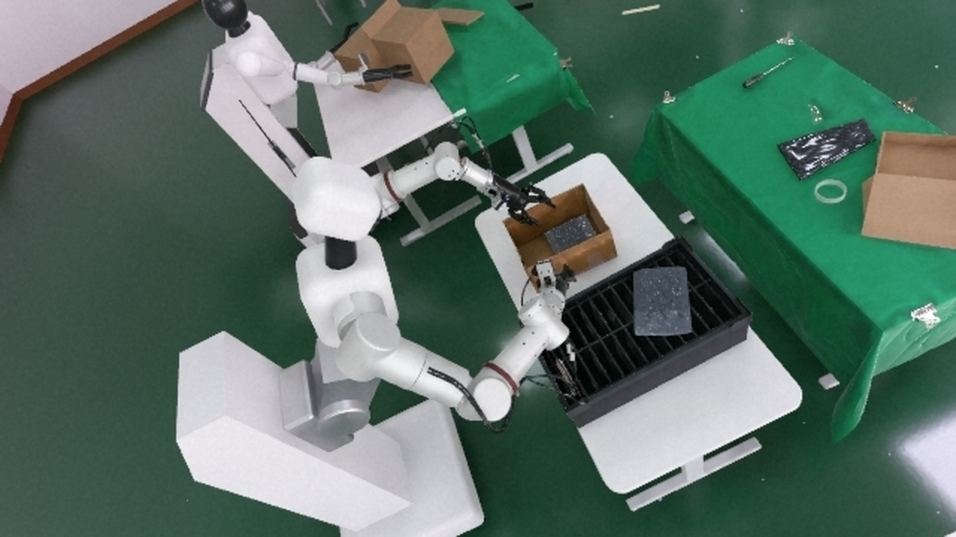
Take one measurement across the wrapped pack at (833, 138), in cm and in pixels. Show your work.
Actual size ≈ 29.8 cm
Edge pixels: (787, 163), (866, 121)
Size in the image = √((866 − 787)² + (163 − 121)²) = 89 px
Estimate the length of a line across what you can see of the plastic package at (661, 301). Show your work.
Actual size ≈ 15.2 cm
Edge pixels: (633, 301), (688, 301)
Size in the image = 688 − 633 = 55 px
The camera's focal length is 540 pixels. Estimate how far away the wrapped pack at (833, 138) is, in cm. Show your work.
Distance = focal length × actual size ÷ size in the image = 540 × 29.8 ÷ 89 = 180.8 cm
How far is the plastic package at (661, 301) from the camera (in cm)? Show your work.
Distance = focal length × actual size ÷ size in the image = 540 × 15.2 ÷ 55 = 149.2 cm
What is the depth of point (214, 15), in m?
2.386
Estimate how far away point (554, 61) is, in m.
2.636
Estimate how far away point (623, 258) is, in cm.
185.9
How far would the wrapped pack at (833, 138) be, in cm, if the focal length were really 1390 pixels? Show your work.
Distance = focal length × actual size ÷ size in the image = 1390 × 29.8 ÷ 89 = 465.4 cm
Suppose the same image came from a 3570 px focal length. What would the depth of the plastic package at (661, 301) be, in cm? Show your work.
Distance = focal length × actual size ÷ size in the image = 3570 × 15.2 ÷ 55 = 986.6 cm
